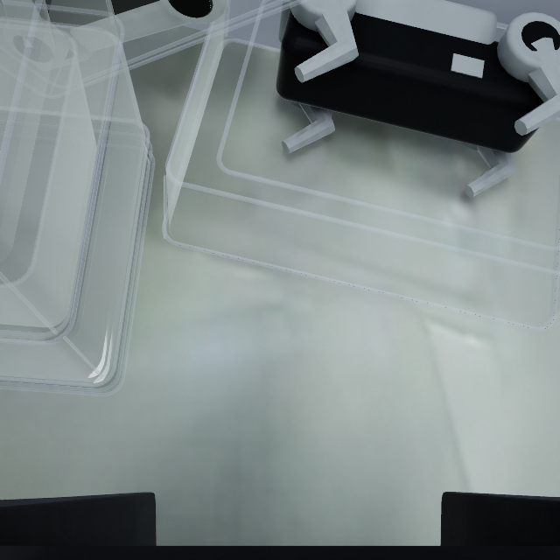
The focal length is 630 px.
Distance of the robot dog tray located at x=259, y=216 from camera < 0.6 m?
Yes.
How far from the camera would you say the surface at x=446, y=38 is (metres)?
0.240
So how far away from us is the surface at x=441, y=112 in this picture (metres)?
0.250
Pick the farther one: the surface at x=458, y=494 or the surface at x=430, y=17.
surface at x=430, y=17
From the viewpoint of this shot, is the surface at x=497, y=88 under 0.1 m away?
No.
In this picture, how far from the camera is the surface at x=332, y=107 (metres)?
0.261
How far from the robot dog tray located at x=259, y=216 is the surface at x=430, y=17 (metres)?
0.103
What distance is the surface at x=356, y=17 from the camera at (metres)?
0.240
